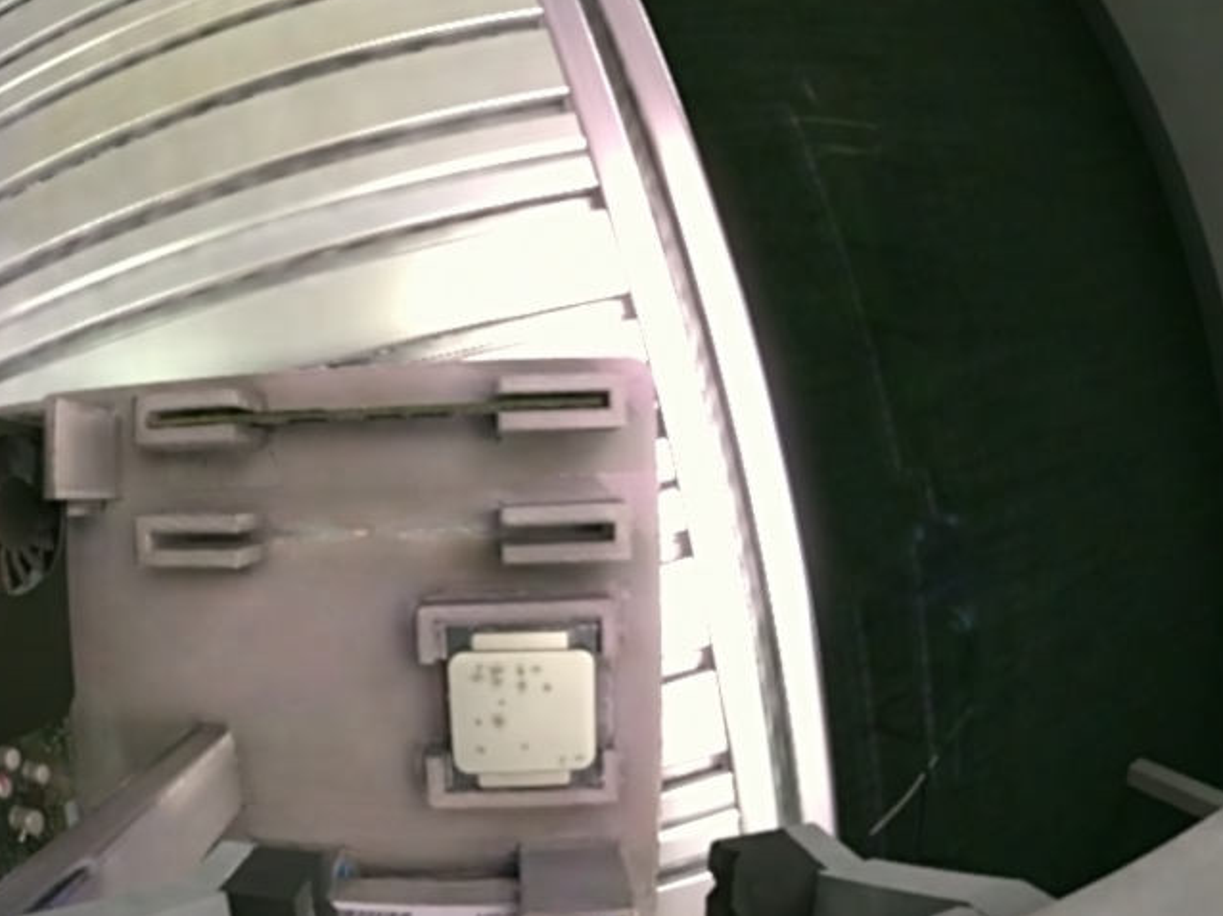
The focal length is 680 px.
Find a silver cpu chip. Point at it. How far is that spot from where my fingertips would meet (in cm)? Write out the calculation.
Where the fingertips would meet: at (521, 894), depth ≈ 8.0 cm
Silver cpu chip: at (507, 709), depth ≈ 19.2 cm
Forward = object depth - fingertip depth = 19.2 - 8.0 = 11.2 cm
Right of the fingertips ≈ -0.3 cm
Down from the fingertips ≈ 1.3 cm
Total distance = √(forward² + right² + down²) = √(11.2² + (-0.3)² + 1.3²) = 11.3 cm
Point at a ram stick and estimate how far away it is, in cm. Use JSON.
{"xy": [365, 412], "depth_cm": 18.2}
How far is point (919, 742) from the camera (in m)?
1.043
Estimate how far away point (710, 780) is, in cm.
21.3
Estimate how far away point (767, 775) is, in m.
0.213
